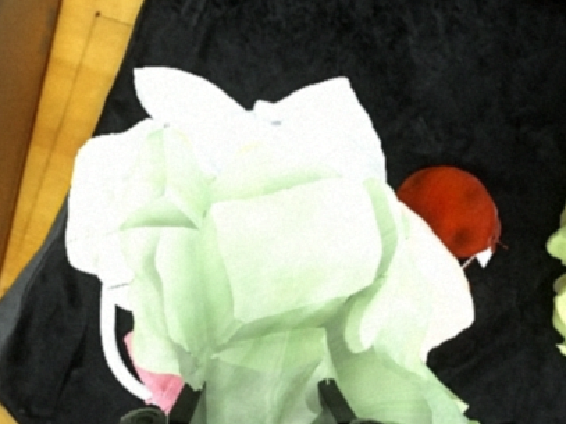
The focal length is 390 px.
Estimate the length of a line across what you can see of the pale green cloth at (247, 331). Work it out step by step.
Physical size ≈ 13.1 cm
Endpoints: (145, 369), (418, 269)
Size in the image = √((418 - 145)² + (369 - 269)²) = 291 px
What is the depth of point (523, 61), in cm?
36.7
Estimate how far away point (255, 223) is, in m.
0.15
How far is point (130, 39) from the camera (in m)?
0.40
